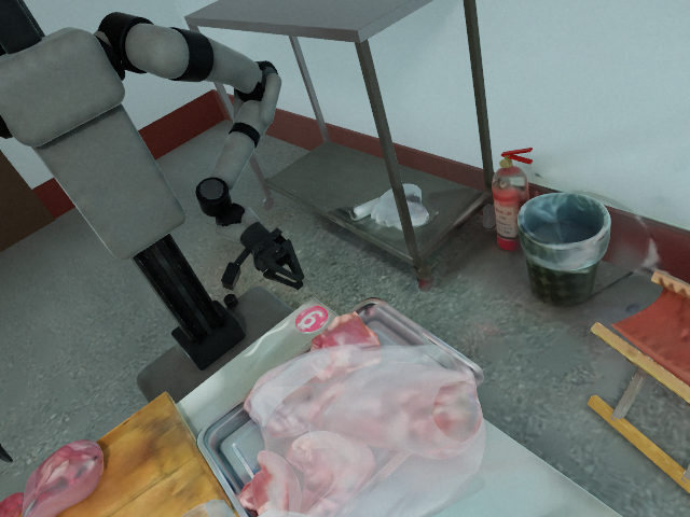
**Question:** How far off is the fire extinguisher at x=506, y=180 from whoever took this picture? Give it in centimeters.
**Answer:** 155.5

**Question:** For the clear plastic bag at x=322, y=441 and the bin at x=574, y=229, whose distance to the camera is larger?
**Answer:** bin

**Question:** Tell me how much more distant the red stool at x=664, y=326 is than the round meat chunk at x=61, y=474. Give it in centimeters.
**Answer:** 18.5

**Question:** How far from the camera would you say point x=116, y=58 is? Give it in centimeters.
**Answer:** 89.1

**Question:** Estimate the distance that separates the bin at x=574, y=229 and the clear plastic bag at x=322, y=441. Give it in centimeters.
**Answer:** 106.4

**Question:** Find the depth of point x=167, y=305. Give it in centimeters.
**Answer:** 129.1

